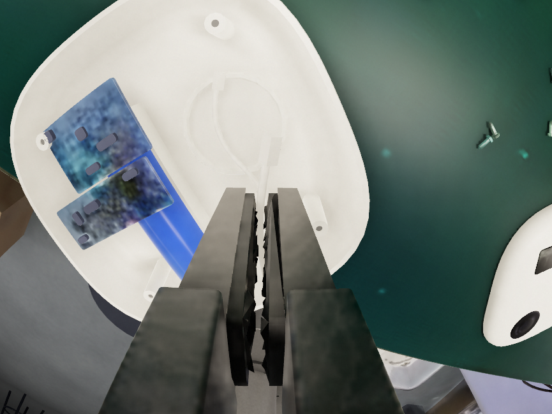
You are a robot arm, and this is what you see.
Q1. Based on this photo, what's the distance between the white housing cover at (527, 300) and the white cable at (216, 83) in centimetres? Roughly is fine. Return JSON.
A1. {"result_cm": 20}

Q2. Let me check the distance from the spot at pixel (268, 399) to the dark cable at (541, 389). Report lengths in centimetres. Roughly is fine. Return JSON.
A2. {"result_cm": 65}

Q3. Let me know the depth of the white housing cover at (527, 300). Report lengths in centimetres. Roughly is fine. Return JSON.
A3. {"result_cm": 14}

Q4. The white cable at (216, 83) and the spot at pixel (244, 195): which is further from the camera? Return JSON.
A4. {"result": "white cable at (216, 83)"}

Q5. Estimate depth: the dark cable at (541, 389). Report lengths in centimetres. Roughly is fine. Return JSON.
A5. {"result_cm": 32}

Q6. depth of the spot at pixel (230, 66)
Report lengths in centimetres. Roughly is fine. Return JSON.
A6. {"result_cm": 10}

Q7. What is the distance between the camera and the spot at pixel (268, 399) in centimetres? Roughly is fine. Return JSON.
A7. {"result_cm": 75}

